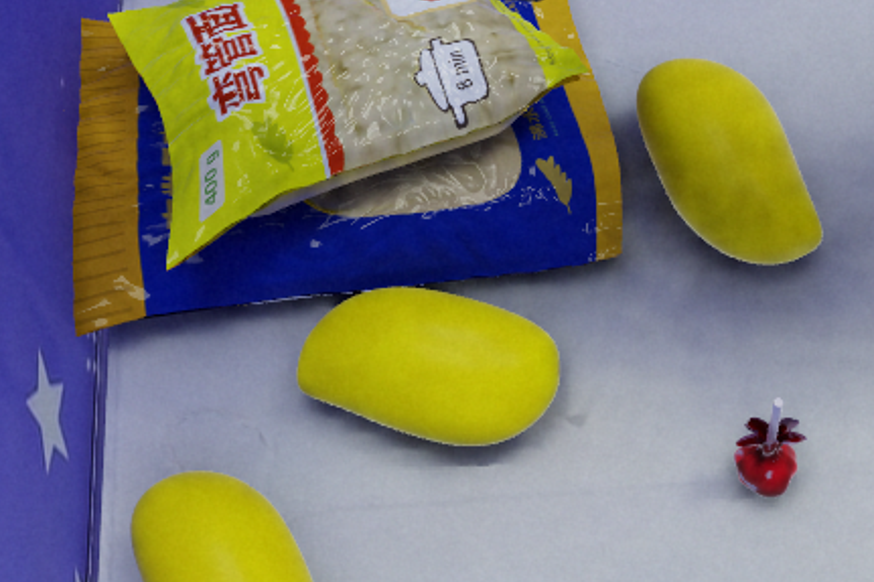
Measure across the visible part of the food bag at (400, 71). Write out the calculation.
Actual size ≈ 18.4 cm
Endpoints: (166, 134), (545, 33)
Size in pixels = √((545 − 166)² + (134 − 33)²) = 392 px
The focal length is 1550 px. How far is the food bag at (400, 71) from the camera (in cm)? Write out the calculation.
Depth = focal length × actual size / size in pixels = 1550 × 18.4 / 392 = 72.8 cm
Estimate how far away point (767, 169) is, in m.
0.695
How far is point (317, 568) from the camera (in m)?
0.663
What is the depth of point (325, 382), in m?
0.676
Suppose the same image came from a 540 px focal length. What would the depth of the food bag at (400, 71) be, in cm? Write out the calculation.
Depth = focal length × actual size / size in pixels = 540 × 18.4 / 392 = 25.3 cm
